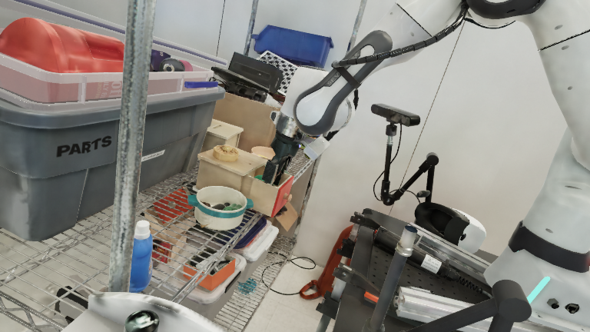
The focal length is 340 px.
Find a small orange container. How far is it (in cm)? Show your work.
Position in the image: (209, 281)
Endpoints: (206, 288), (235, 258)
Span in the image = sqrt((235 - 206)^2 + (288 - 258)^2) = 42 px
Physical span ≈ 14.7 cm
Distance = focal length * physical span / span in the image = 340 * 14.7 / 42 = 119.0 cm
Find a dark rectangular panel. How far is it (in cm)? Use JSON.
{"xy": [243, 75], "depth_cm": 138.4}
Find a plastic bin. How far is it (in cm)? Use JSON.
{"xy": [107, 101], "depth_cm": 62.0}
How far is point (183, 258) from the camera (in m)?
1.316
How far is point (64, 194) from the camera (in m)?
0.626
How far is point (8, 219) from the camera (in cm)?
61.8
